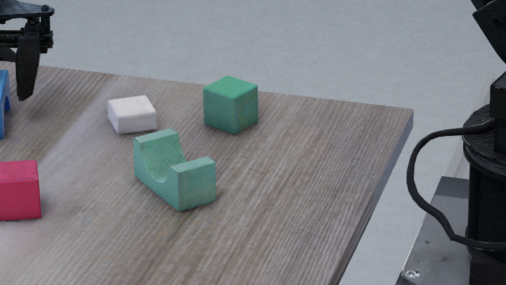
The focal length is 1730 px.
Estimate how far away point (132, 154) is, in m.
1.216
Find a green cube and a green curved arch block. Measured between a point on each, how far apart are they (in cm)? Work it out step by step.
Green cube: at (223, 107), depth ≈ 123.9 cm
Green curved arch block: at (184, 185), depth ≈ 113.1 cm
Gap in the image plane ≈ 5.8 cm
Depth gap = 123.9 - 113.1 = 10.8 cm
Straight-line distance = √(gap in the image plane² + depth gap²) = √(5.8² + 10.8²) = 12.3 cm
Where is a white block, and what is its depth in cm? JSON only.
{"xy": [138, 107], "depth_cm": 125.0}
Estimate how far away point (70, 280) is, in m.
1.060
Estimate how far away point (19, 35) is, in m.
1.232
